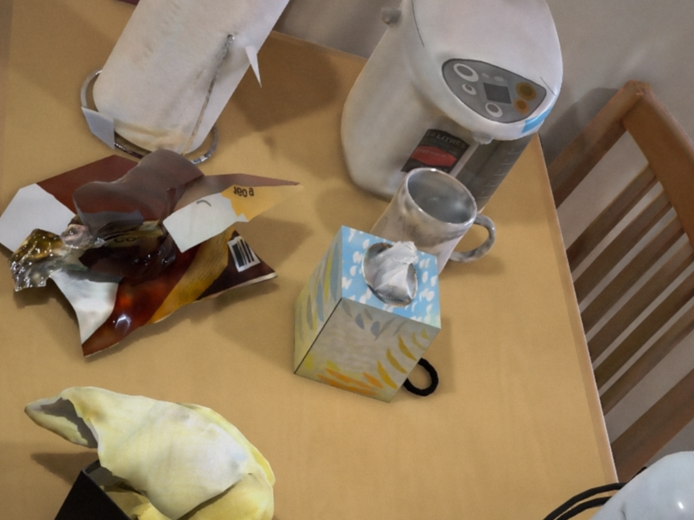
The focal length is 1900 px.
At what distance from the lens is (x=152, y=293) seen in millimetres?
1990

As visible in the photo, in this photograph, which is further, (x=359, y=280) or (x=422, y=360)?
(x=422, y=360)

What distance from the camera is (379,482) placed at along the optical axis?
6.562 feet

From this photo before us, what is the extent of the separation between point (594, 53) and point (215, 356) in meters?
0.830

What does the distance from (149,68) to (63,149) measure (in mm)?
134

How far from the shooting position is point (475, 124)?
2162mm

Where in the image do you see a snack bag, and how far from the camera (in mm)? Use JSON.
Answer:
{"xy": [174, 196], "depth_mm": 1998}

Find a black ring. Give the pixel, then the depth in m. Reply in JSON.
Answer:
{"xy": [411, 386], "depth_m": 2.109}

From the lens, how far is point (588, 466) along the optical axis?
7.070ft

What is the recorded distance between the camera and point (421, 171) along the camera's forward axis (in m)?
2.232

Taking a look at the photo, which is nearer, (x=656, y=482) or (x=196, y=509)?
(x=656, y=482)

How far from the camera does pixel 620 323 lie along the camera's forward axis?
2554 mm

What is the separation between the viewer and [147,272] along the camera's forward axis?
198.2cm

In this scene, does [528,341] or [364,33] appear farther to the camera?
[364,33]

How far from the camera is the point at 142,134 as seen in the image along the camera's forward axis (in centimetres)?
217.8

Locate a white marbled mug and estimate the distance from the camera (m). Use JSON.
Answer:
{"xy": [412, 214], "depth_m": 2.182}

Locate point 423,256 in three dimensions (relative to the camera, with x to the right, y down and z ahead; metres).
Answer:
(0.084, -0.004, 2.077)

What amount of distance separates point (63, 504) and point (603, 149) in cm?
115.3

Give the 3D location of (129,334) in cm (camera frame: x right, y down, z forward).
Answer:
(-22.7, 7.8, 199.3)

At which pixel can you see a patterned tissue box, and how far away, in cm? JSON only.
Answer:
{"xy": [358, 292], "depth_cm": 199.1}

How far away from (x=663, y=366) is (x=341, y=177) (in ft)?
3.107
